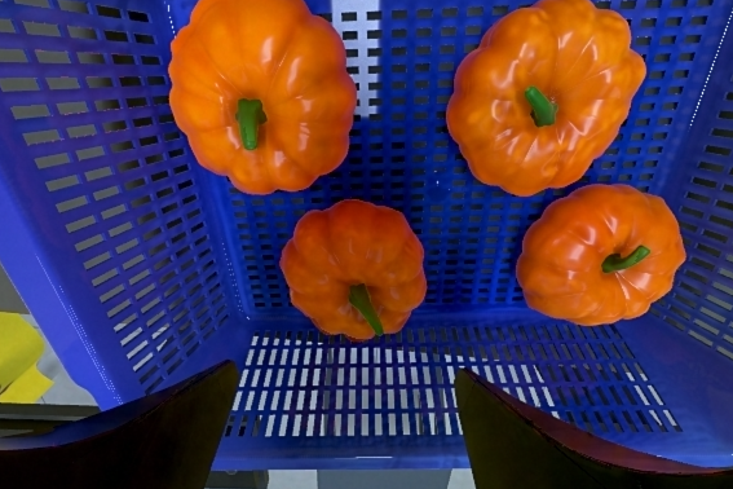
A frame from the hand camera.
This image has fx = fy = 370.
Q: Tell me the width of the orange pumpkin at (366, 249) in the real world.
A: 7.8 centimeters
